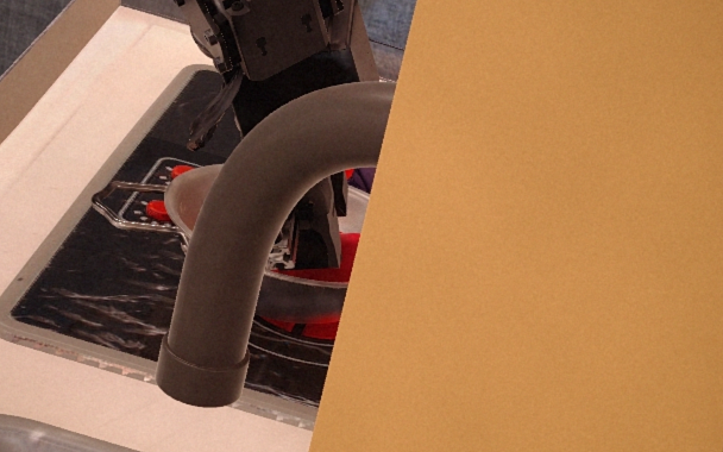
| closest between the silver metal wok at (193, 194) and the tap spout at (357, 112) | the tap spout |
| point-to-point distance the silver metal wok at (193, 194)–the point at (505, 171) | 19.4 inches |
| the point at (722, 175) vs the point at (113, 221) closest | the point at (722, 175) |
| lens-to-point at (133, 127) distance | 42.1 inches |
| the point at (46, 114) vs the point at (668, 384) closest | the point at (668, 384) |
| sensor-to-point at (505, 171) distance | 19.1 inches |
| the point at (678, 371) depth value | 19.5 inches |
